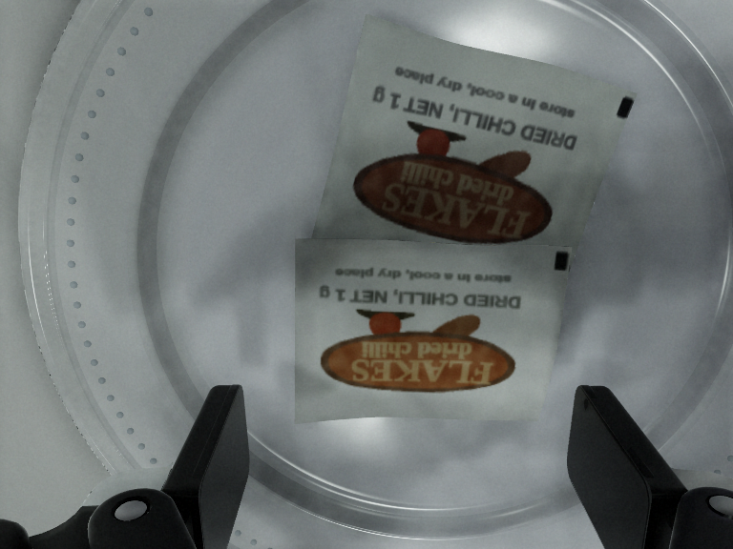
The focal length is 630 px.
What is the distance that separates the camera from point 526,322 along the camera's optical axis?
0.486ft

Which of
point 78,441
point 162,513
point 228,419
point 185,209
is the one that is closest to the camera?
point 162,513

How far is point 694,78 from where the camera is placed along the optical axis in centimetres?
13.4

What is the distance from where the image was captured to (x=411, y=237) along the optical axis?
0.474 feet

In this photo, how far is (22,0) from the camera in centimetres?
13.4

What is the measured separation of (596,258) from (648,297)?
0.055 ft

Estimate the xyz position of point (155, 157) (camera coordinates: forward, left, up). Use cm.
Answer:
(13.8, 4.6, 2.6)

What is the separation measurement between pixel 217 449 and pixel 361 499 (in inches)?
2.79

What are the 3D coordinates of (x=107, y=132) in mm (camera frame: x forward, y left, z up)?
(133, 55, 30)

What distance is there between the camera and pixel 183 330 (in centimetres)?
15.4

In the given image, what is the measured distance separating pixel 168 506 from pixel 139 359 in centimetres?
6.8

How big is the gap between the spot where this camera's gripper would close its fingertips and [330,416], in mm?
26

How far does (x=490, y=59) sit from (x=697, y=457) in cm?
10.9

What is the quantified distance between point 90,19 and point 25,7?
2.3 centimetres

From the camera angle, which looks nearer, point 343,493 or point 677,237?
point 677,237

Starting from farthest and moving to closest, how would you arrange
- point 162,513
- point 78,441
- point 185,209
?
point 78,441 > point 185,209 > point 162,513

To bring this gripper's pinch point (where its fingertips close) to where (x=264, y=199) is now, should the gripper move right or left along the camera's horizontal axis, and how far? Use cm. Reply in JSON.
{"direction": "left", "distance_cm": 3.2}

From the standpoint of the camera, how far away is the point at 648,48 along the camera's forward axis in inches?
5.28

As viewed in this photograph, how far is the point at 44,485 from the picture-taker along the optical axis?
0.170 meters

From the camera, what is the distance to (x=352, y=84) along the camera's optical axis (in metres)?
0.134

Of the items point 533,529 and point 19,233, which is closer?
point 19,233

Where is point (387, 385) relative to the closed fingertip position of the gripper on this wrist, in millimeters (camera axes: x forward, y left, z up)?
(14, 4, 2)

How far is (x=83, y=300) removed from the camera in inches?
5.65

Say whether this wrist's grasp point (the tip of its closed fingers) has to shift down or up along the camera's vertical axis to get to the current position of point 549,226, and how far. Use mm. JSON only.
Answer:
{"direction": "up", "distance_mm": 41}

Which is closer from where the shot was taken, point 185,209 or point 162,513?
point 162,513

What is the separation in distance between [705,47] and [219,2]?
9.9 centimetres

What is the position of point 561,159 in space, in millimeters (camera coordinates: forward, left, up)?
(139, -43, 25)
